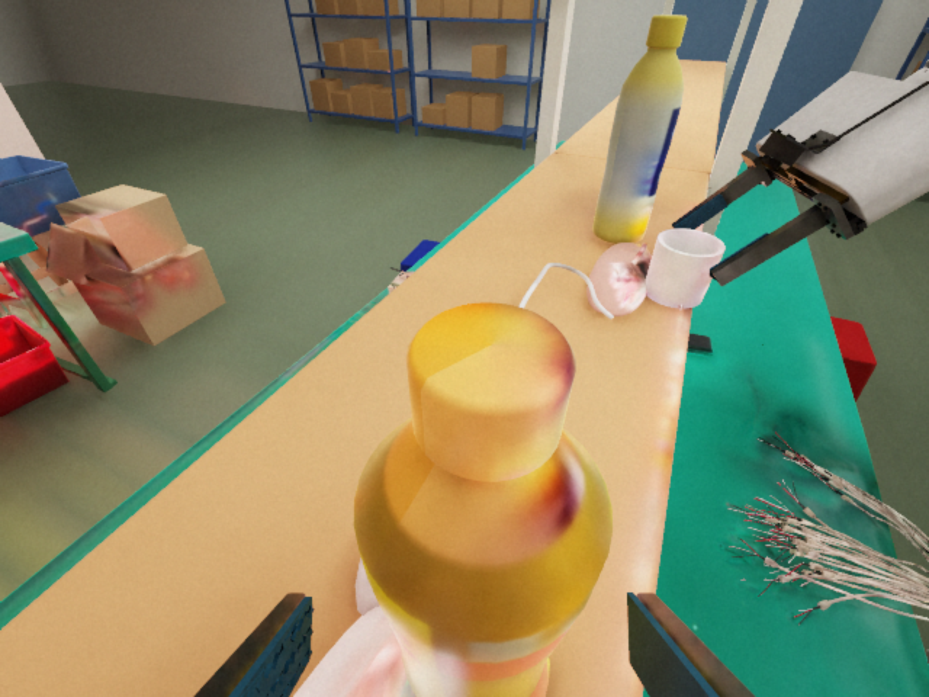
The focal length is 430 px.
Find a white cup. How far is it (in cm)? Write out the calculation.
Pixel: (675, 270)
Opposite edges: (670, 306), (695, 229)
Size in pixels = sqrt((695 - 670)**2 + (306 - 229)**2) = 81 px
Actual size ~ 8.6 cm
Distance from the camera = focal length * actual size / size in pixels = 430 * 8.6 / 81 = 45.7 cm
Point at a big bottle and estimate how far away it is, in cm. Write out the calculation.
Pixel: (636, 113)
Opposite edges: (609, 137), (667, 152)
Size in pixels = sqrt((667 - 609)**2 + (152 - 137)**2) = 60 px
Actual size ~ 6.7 cm
Distance from the camera = focal length * actual size / size in pixels = 430 * 6.7 / 60 = 48.0 cm
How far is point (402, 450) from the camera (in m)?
0.11
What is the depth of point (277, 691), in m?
0.11
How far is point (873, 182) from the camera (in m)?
0.33
